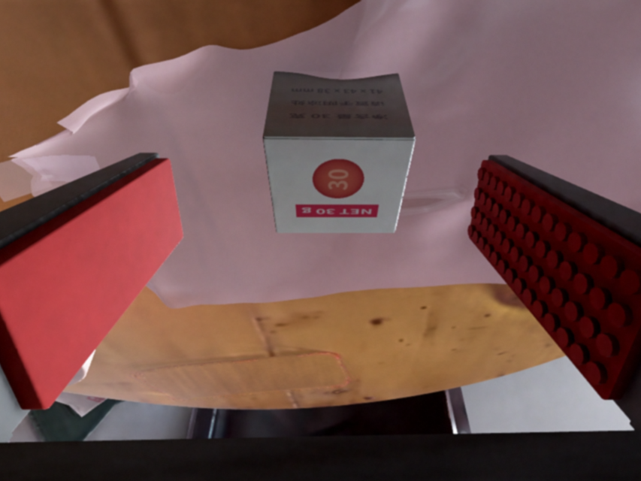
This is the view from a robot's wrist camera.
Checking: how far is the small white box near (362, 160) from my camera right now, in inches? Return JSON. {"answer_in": 4.4}
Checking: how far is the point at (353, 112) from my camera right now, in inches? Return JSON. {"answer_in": 4.5}
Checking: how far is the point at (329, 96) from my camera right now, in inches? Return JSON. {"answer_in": 4.7}
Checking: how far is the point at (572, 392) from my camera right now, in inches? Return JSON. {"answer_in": 57.7}
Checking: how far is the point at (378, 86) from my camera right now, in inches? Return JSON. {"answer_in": 4.9}
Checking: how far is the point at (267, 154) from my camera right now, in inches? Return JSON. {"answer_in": 4.3}
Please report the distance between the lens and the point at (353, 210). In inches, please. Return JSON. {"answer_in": 5.0}
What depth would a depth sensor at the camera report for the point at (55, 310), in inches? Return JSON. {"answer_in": 2.1}
